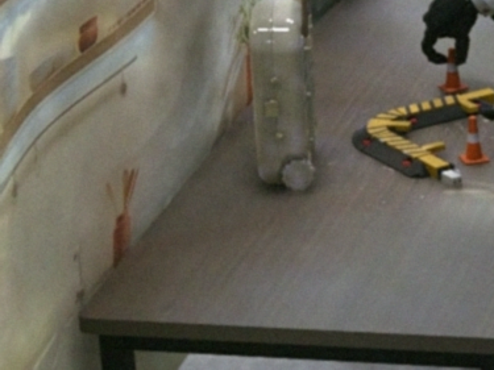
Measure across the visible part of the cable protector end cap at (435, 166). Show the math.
Physical span: about 7.7 cm
Edge pixels: (408, 166), (454, 166)
Span in pixels = 454 - 408 = 46 px
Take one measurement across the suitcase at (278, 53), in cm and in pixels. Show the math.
Physical span: about 10.2 cm
Edge pixels: (250, 54), (312, 52)
Span in pixels = sqrt((312 - 250)^2 + (54 - 52)^2) = 62 px
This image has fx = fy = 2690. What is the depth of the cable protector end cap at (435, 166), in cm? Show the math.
Distance = focal length * physical span / span in pixels = 2690 * 7.7 / 46 = 450.3 cm
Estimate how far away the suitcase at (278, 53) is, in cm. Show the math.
Distance = focal length * physical span / span in pixels = 2690 * 10.2 / 62 = 442.5 cm
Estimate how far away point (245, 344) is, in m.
3.965
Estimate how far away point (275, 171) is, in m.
4.399
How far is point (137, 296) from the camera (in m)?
4.030
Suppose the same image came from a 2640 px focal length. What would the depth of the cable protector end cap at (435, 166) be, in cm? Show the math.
Distance = focal length * physical span / span in pixels = 2640 * 7.7 / 46 = 441.9 cm
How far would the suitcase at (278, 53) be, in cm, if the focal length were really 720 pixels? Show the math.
Distance = focal length * physical span / span in pixels = 720 * 10.2 / 62 = 118.5 cm
